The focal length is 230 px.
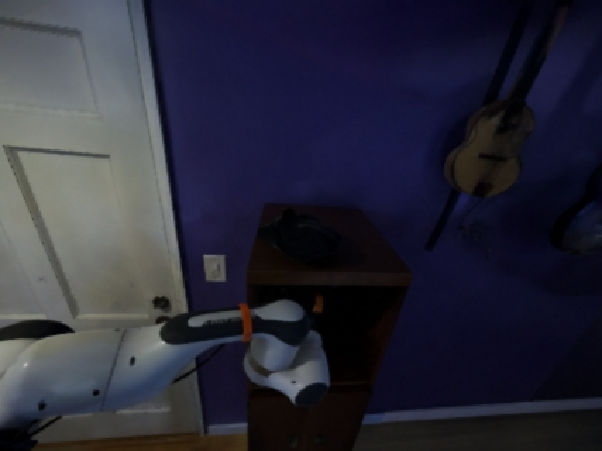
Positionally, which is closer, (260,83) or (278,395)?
(278,395)

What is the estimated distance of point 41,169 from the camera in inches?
30.47

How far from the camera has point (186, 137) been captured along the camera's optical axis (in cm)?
74.2

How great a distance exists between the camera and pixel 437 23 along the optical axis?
647 millimetres

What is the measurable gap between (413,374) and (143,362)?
1.503 m

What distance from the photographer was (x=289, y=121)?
2.419 feet

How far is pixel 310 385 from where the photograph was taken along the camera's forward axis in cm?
43.6

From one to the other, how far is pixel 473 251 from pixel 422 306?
35.2cm

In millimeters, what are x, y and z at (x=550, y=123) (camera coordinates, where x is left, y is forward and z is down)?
(-899, 779, -368)

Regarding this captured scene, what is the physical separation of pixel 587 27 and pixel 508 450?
2217 millimetres

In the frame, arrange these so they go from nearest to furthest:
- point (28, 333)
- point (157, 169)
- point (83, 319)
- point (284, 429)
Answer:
point (28, 333)
point (284, 429)
point (157, 169)
point (83, 319)

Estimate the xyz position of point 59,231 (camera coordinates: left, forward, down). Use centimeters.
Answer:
(83.8, 86.2, 2.1)

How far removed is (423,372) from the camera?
134.1cm

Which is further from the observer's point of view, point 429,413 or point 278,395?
point 429,413

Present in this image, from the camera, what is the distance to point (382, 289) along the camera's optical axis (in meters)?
0.610

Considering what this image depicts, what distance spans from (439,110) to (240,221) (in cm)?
78.5

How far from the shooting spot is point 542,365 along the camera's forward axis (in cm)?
140.6
